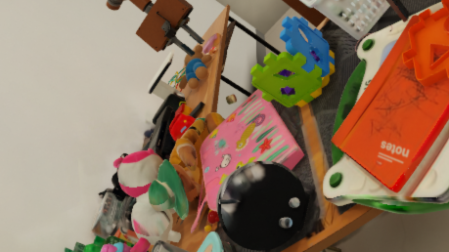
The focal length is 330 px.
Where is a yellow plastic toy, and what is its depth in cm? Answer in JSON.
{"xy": [310, 75], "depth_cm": 56.0}
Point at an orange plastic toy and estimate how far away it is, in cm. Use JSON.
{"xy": [426, 31], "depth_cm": 38.0}
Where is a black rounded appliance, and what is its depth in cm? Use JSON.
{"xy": [253, 200], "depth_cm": 42.2}
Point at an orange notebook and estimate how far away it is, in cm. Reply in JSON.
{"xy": [388, 101], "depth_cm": 38.1}
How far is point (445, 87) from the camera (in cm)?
31.9
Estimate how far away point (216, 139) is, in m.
0.735
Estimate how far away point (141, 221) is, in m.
0.703
